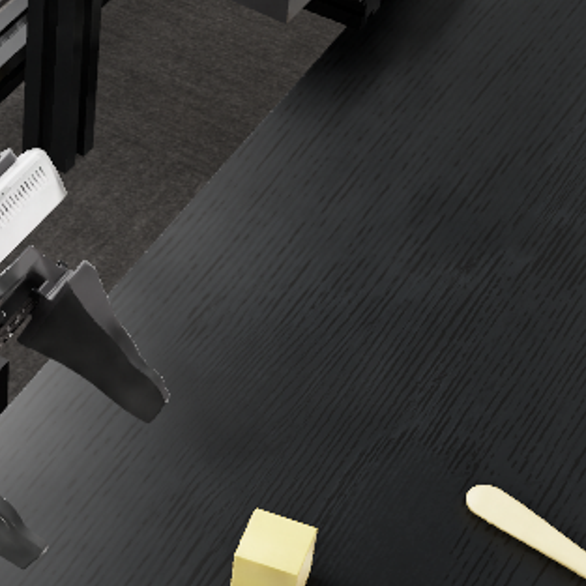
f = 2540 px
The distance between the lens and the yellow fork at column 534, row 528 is 1.4 m.
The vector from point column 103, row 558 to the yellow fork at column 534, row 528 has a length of 0.2 m.
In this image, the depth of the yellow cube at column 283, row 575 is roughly 1.3 m.
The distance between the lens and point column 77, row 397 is 1.4 m.
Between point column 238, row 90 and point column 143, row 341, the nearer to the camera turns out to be point column 143, row 341.
